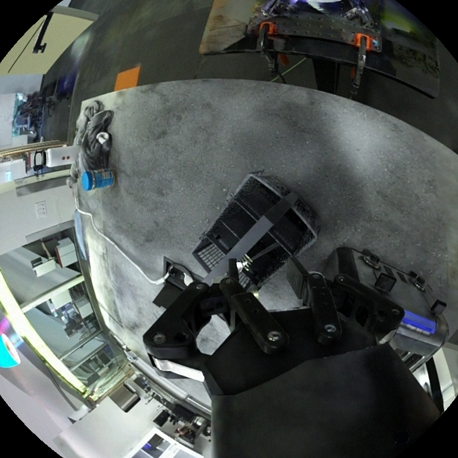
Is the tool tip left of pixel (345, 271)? yes
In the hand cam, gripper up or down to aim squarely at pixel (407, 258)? down
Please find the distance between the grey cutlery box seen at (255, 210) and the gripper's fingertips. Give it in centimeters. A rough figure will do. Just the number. 19
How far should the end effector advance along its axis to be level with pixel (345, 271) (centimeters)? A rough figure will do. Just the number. 9
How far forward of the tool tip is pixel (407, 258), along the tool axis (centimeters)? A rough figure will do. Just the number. 11
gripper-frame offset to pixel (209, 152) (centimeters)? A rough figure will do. left by 7, up by 14, forward by 33
